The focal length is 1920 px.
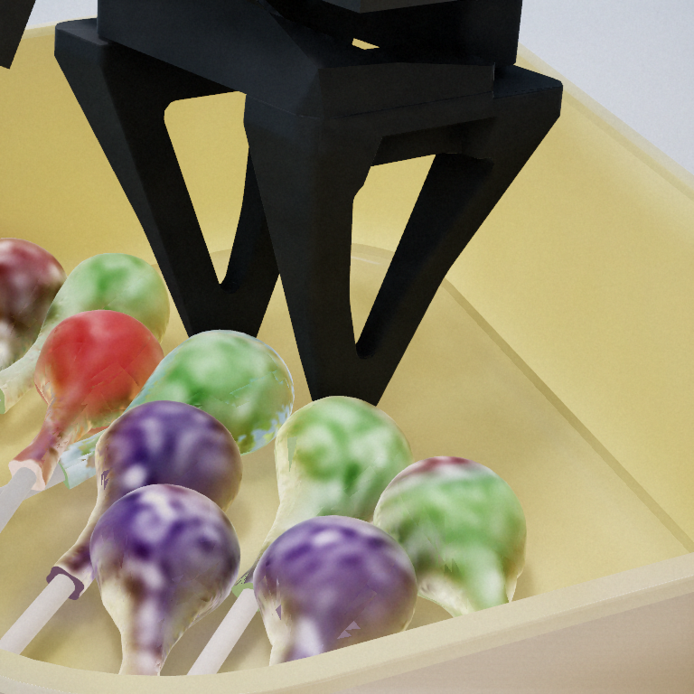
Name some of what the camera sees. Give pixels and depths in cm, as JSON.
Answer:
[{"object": "purple lollipop", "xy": [164, 570], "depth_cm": 33.7}]

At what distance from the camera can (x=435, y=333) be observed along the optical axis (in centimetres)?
44.2

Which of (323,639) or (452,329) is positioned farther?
(452,329)

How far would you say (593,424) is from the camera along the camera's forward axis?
39.4cm

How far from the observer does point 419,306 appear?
0.396 metres

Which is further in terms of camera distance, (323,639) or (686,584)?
(323,639)

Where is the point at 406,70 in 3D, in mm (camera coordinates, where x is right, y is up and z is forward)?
(11, 50, 348)

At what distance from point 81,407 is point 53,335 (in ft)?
0.063

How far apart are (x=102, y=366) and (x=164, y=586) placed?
0.238ft

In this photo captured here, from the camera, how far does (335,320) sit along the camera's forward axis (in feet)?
1.247

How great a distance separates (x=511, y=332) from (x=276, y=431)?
0.064m

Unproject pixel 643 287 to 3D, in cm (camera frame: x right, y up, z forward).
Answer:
(5.8, 1.2, 37.2)

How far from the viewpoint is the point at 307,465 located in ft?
1.194

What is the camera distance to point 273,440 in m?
0.405

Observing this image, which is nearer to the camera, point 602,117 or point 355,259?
point 602,117

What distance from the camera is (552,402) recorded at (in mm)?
408

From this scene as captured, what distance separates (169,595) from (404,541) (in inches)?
1.71

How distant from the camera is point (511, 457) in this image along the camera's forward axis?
39.7 cm
